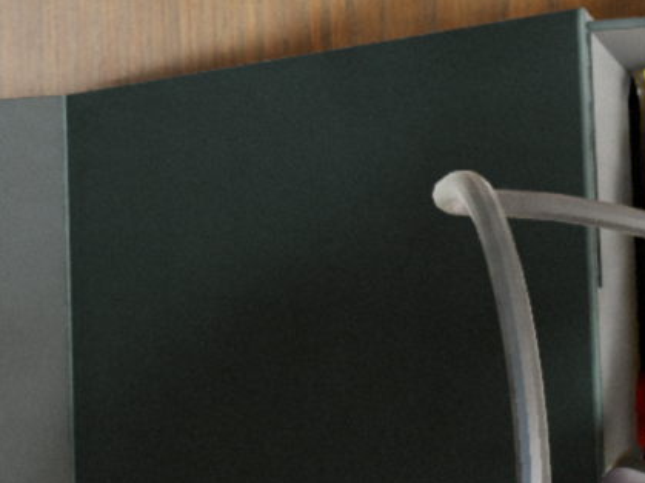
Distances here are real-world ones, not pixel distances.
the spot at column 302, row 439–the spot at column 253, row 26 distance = 13.2 cm
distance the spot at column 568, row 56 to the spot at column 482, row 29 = 2.9 cm
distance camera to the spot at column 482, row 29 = 89.9 cm
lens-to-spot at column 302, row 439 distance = 92.5 cm
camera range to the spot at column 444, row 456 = 89.5 cm
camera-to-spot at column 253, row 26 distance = 98.2 cm
